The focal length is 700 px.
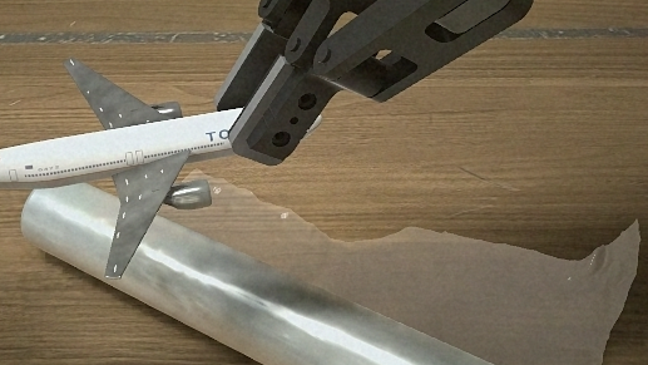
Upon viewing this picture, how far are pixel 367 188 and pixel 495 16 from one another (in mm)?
274

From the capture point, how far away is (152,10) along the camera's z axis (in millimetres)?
641

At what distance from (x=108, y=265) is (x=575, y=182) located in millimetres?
346

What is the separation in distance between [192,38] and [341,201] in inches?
9.71

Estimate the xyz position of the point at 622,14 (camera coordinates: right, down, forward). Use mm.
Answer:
(272, -154, 657)

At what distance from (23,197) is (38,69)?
0.164 metres

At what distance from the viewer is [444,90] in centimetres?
54.5

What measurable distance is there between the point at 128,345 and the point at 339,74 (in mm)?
211

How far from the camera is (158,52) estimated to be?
22.86 inches

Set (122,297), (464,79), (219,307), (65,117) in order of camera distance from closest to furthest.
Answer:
1. (219,307)
2. (122,297)
3. (65,117)
4. (464,79)

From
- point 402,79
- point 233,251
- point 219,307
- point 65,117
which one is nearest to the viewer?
point 402,79

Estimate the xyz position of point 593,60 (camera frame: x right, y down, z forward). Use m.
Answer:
(0.220, -0.100, 0.588)

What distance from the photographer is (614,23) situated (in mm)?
642

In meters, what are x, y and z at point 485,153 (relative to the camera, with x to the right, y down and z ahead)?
(0.109, -0.020, 0.484)

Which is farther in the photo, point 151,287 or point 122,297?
point 122,297

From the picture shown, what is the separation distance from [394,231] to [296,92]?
0.212 m

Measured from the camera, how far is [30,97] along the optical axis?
52.1 centimetres

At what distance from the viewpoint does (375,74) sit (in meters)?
0.208

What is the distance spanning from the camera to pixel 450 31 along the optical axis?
0.191 metres

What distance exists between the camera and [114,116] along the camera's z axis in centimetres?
26.0

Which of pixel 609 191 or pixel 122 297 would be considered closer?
pixel 122 297

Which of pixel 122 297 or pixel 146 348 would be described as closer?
pixel 146 348

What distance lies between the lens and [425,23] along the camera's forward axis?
18.2 centimetres
